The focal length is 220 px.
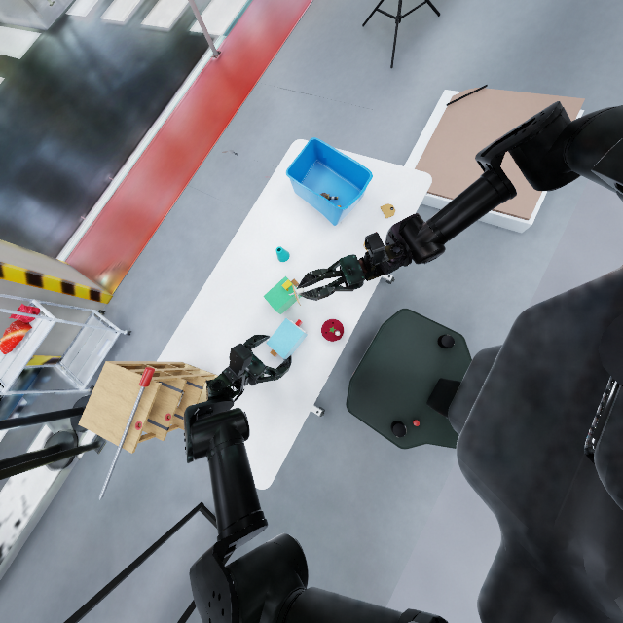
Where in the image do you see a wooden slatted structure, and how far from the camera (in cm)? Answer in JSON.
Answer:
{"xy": [150, 418], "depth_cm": 60.7}

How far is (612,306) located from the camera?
0.164 metres

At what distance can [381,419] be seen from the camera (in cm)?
106.5

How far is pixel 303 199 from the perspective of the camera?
0.861 m

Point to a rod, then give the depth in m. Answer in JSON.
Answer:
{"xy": [144, 382], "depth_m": 0.519}

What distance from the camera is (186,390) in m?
0.695

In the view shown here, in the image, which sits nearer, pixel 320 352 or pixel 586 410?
pixel 586 410

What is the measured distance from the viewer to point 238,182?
79.06 inches

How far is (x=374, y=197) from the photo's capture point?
816 millimetres

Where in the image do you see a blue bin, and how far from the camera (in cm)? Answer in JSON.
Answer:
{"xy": [337, 166], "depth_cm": 84.2}

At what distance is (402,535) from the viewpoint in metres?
1.201

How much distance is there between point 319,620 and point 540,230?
6.666 ft

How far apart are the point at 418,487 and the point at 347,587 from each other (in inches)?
25.76

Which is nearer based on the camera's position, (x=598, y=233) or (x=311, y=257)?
(x=311, y=257)

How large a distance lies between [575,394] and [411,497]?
1.497 meters

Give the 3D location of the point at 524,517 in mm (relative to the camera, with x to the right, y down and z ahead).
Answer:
(144, 139, 150)

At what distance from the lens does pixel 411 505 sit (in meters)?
1.222

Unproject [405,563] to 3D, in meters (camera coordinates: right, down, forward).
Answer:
(0.497, 1.331, 1.173)

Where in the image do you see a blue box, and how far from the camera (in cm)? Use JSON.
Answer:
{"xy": [291, 341], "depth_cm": 70.2}

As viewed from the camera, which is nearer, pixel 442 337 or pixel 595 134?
pixel 595 134

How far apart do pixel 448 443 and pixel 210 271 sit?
1.926m
